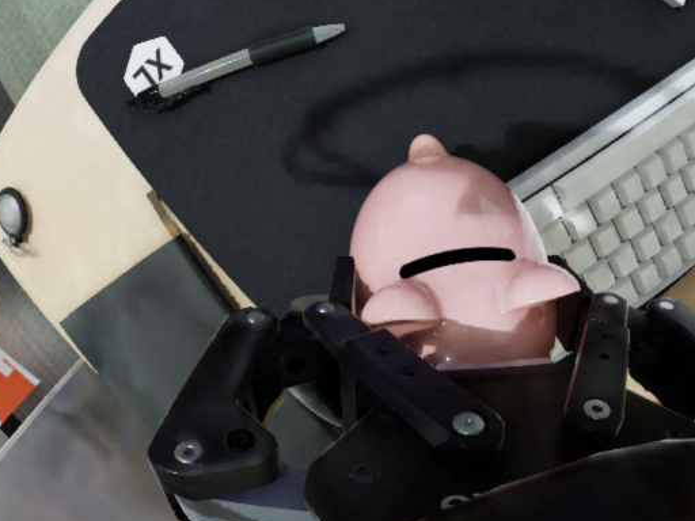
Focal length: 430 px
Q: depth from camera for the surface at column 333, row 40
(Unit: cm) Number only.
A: 22.2
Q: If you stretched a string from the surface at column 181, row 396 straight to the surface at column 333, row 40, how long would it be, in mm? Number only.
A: 208
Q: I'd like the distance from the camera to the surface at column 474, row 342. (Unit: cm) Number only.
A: 10.9
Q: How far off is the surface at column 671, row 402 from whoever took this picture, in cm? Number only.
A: 9.7
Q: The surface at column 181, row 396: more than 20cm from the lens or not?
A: No
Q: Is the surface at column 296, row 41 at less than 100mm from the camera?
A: No
